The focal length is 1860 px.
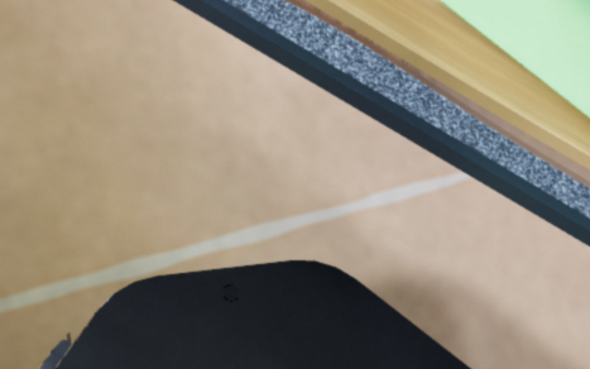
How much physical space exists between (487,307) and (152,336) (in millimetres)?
488

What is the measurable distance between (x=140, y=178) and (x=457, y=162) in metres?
0.468

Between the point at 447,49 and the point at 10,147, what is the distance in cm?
51.9

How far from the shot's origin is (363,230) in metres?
1.698

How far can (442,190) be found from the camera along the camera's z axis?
68.48 inches

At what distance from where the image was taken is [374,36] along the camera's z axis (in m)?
1.209

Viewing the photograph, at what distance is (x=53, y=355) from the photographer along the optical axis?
141.5cm

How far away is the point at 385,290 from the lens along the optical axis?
5.542 ft

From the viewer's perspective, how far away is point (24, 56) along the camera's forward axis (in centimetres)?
162.7

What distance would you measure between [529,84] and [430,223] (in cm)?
50.5

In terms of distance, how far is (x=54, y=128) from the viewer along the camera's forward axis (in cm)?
161.9

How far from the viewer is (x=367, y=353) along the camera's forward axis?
4.515 feet

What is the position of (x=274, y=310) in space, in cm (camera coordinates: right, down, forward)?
(-1.5, 9.2, 135.9)

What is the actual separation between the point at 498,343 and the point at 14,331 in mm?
451

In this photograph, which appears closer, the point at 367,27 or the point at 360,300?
the point at 367,27

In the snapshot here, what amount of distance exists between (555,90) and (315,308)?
260 mm

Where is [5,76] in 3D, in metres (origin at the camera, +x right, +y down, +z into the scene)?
(-0.252, -0.094, 1.616)

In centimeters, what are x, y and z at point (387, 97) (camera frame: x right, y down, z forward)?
(6.0, -5.7, 121.6)

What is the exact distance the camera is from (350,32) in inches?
47.79
